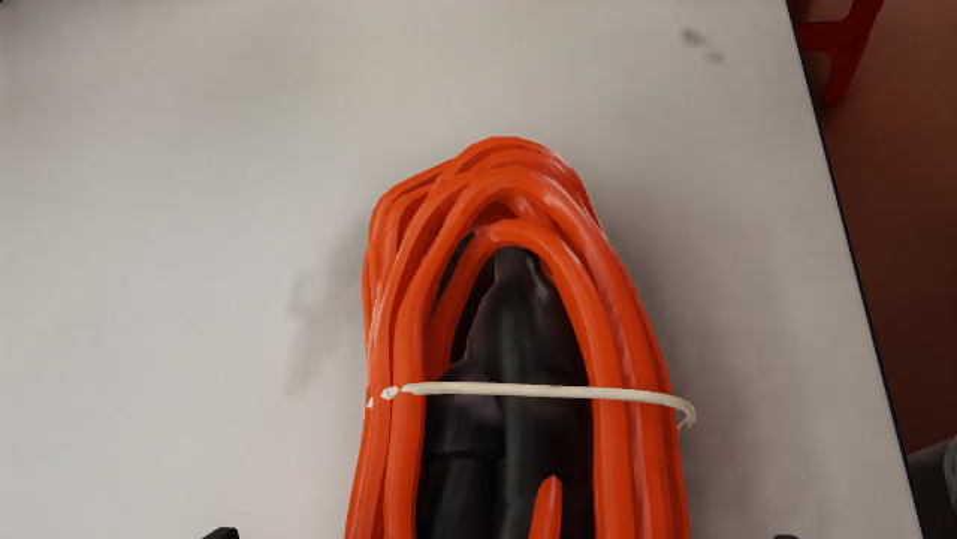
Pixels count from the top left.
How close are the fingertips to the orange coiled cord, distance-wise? Around 42 mm, I'd say.
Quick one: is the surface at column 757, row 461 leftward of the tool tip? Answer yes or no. no
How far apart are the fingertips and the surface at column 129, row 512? 105 mm, roughly.
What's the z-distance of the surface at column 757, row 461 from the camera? Somewhere near 160 mm.
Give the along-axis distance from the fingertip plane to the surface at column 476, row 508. Roughly 16 mm.
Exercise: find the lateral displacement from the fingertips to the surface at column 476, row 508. About 5 mm to the left, I think.
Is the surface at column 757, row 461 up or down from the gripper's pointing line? Shift down.
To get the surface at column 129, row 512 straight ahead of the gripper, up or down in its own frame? It's down in the gripper's frame.
